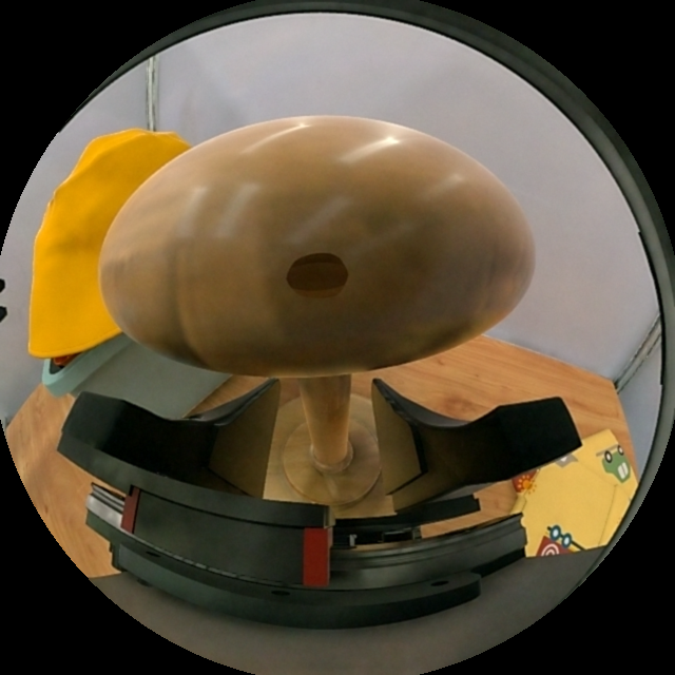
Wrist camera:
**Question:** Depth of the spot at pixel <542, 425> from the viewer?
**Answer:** 2.8 centimeters

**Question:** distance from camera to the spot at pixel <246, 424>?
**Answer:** 8.8 centimeters

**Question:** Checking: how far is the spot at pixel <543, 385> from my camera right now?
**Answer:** 25.3 centimeters

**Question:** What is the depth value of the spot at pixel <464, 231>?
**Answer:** 1.9 centimeters

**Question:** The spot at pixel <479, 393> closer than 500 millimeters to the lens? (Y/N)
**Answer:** Y

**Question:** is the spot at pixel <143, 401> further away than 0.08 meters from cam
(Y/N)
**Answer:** Y

